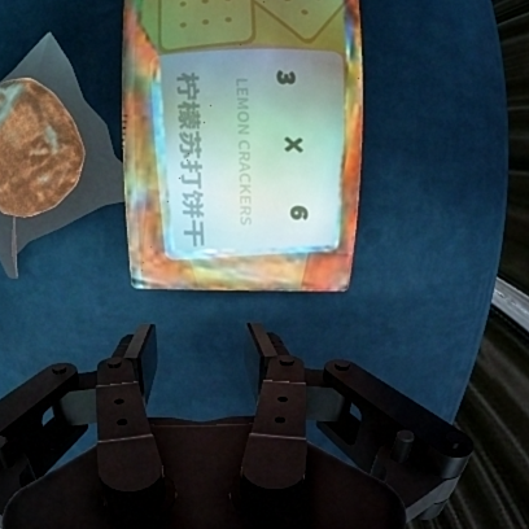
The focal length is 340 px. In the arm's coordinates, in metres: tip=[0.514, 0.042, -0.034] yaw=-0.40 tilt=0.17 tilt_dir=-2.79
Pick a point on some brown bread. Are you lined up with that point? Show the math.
Brown bread: at (36, 175)
Going straight down, the gripper lands at: (210, 303)
Error right in the image ≈ -0.087 m
Error up in the image ≈ 0.077 m
Image right, in the arm's axes = (cos(yaw), sin(yaw)) = (cos(-0.40), sin(-0.40)) = (0.921, -0.389)
Image up, in the arm's axes = (-sin(yaw), cos(yaw)) = (0.389, 0.921)
Move = error right * image right + error up * image up = -0.087 * (0.921, -0.389) + 0.077 * (0.389, 0.921) = (-0.050, 0.105) m
Target = tip + move = (0.514, 0.042) + (-0.050, 0.105) = (0.464, 0.147) m
Distance to move = sqrt((-0.050)^2 + 0.105^2) = 0.116 m
Lined up (within 0.02 m)? 0.116 >= 0.02, so no
